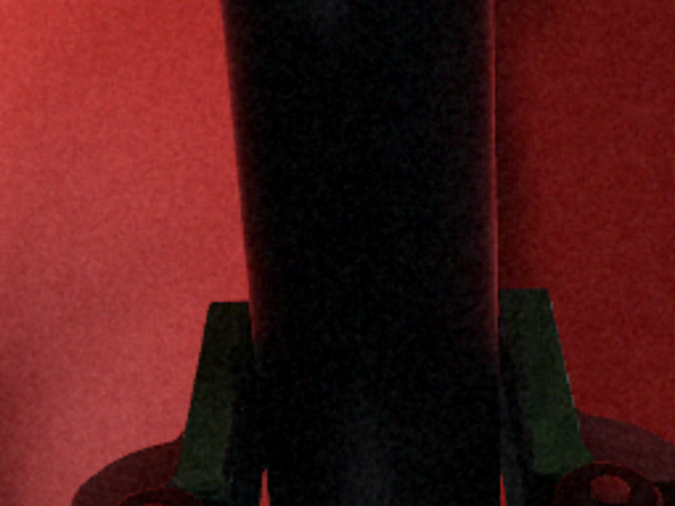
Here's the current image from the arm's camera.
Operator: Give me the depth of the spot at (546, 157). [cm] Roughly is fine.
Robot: 21 cm
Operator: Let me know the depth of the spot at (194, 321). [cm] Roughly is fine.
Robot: 22 cm
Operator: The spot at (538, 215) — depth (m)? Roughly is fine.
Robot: 0.21 m
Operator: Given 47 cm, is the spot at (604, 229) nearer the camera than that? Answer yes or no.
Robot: yes
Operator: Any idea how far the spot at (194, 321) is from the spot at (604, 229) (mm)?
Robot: 85 mm
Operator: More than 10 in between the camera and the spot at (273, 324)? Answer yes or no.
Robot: no
